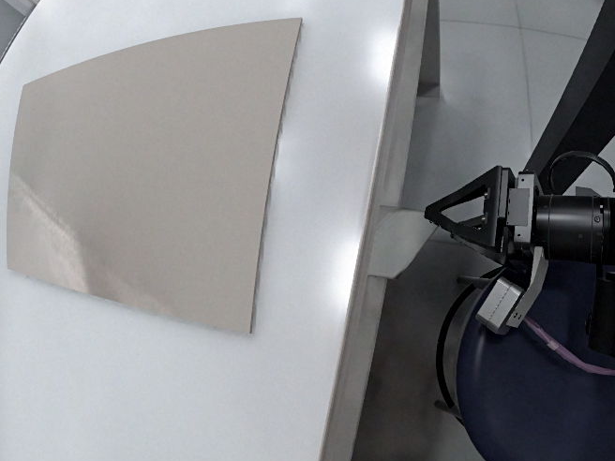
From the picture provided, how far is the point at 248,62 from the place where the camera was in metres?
0.15

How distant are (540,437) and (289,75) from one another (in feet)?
1.37

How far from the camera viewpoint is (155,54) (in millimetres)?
181

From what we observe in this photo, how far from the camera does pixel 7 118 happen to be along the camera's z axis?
0.26m

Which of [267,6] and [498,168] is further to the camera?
[498,168]

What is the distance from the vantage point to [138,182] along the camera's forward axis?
15.5 cm

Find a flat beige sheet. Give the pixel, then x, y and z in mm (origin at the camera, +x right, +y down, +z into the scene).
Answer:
(93, 188), at (-111, -23, 166)

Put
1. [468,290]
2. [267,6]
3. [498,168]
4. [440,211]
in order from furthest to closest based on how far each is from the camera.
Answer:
1. [468,290]
2. [440,211]
3. [498,168]
4. [267,6]

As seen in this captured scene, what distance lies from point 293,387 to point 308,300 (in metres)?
0.03

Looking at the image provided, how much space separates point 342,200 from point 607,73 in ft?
0.94

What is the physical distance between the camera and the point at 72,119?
0.638 ft

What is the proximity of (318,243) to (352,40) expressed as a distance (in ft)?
0.29

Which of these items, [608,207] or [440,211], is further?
[440,211]

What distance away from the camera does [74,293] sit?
0.16 meters

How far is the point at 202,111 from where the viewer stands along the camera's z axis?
6.02 inches

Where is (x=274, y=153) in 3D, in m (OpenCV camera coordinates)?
(-0.013, -0.029, 0.135)

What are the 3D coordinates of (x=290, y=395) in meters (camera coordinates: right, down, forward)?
(-0.007, 0.054, 0.111)

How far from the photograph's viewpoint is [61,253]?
16.4 cm
